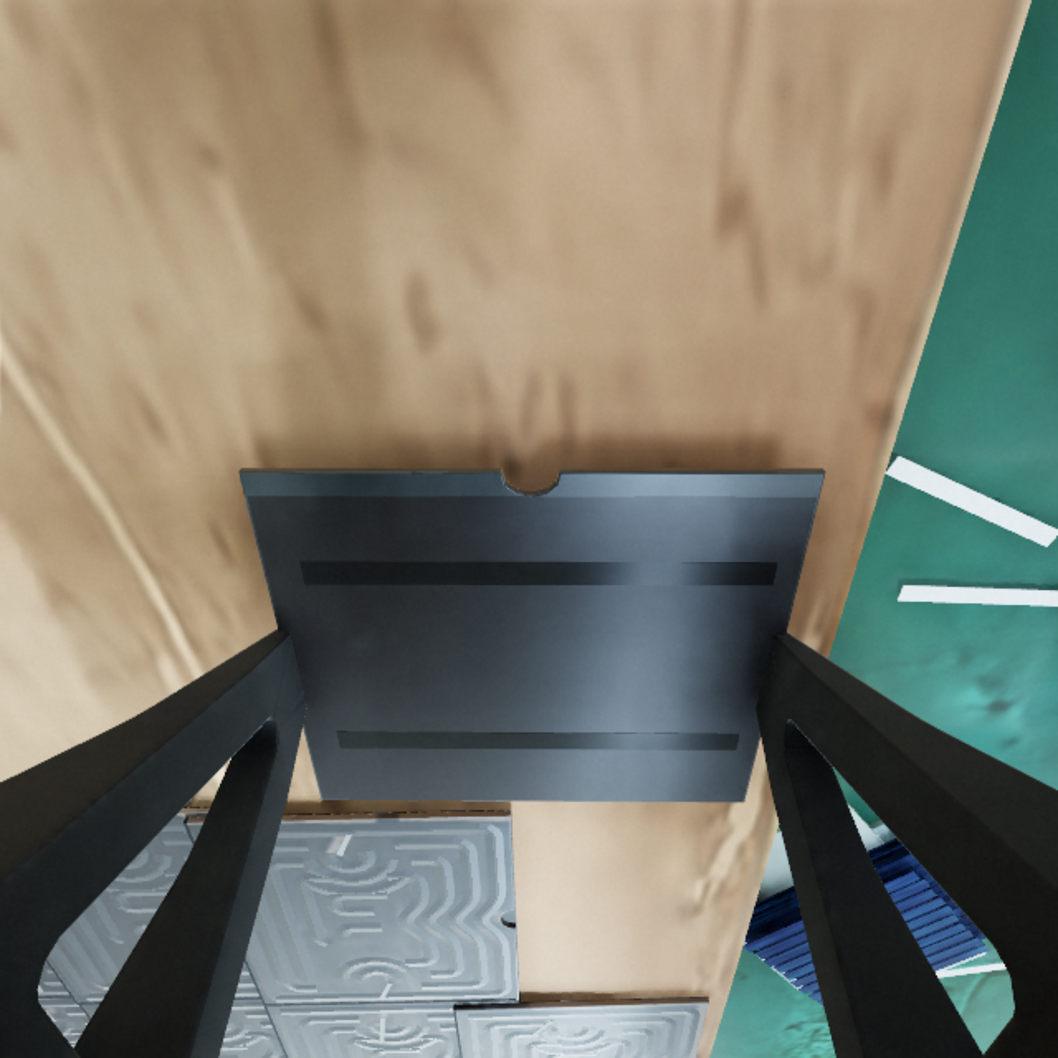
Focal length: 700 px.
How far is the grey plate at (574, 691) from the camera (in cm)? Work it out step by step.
True size ≈ 7.6 cm
Edges: (290, 635), (773, 635)
Apparent size = 773 - 290 = 483 px
Distance from the camera = focal length × true size / apparent size = 700 × 7.6 / 483 = 11.0 cm
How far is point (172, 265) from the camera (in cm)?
9.5
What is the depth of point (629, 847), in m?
0.16
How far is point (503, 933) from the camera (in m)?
0.17
